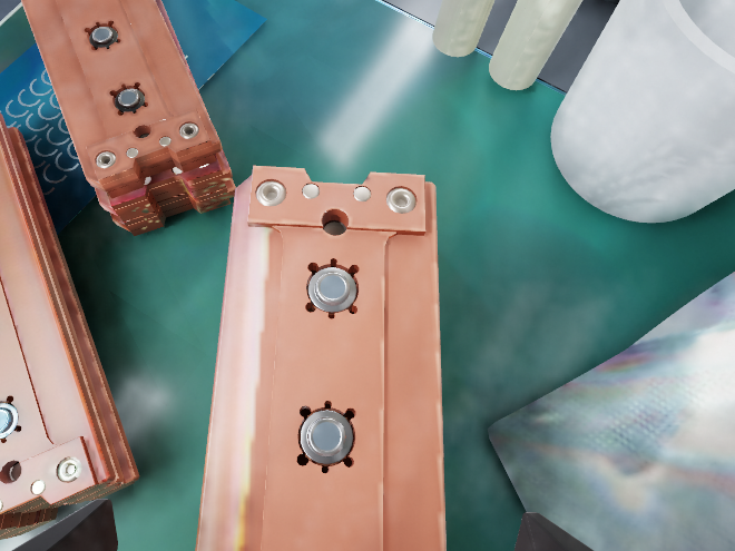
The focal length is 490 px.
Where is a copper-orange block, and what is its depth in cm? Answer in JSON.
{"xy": [130, 60], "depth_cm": 23.2}
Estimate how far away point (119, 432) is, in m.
0.21
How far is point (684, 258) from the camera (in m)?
0.26
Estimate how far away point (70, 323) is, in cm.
21.6
